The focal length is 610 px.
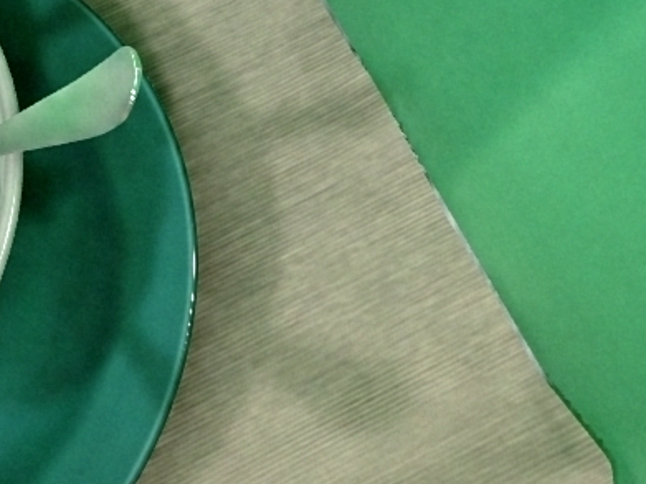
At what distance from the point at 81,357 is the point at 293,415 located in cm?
7.5

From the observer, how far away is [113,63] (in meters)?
0.123

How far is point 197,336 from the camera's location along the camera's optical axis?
211 mm

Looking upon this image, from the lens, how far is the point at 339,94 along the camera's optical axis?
0.237 meters

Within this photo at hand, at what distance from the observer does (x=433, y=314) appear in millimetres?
224

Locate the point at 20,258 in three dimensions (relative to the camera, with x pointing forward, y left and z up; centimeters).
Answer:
(20.2, 10.8, -0.6)

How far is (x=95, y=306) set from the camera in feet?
0.643

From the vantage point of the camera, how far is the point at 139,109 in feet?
0.625

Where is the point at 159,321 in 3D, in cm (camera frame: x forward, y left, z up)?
(17.8, 5.0, -2.4)

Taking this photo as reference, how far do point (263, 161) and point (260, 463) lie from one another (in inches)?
4.32

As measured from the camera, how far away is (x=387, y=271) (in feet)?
0.741

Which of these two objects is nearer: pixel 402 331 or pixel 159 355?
pixel 159 355

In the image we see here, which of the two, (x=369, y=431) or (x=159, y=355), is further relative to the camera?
(x=369, y=431)

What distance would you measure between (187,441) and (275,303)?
0.057 metres

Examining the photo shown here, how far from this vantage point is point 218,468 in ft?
0.664

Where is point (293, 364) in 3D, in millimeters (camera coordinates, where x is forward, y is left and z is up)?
(214, 11, -44)

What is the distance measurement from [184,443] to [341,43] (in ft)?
0.529

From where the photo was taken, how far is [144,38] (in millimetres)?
235

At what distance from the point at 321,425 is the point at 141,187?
102mm

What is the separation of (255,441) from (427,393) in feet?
0.204
